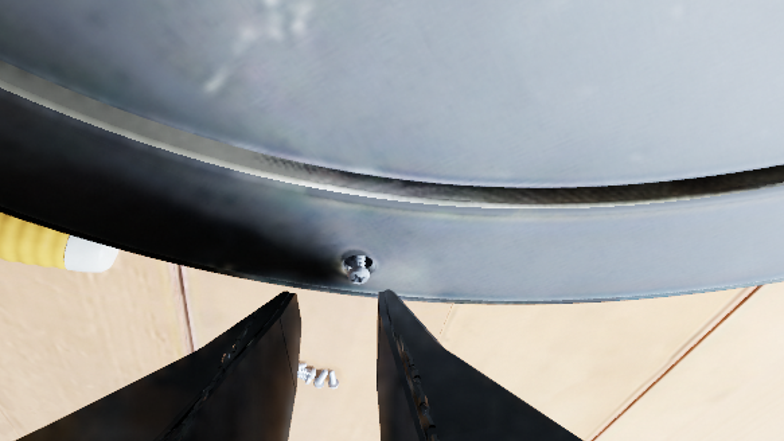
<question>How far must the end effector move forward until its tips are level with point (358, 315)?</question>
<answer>4.5 cm</answer>
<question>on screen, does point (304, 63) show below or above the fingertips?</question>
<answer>above</answer>
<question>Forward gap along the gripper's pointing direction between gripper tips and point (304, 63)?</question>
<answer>0.9 cm</answer>
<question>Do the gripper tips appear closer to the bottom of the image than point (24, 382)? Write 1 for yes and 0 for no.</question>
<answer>0</answer>
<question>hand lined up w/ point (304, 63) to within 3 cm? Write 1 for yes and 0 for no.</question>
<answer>0</answer>
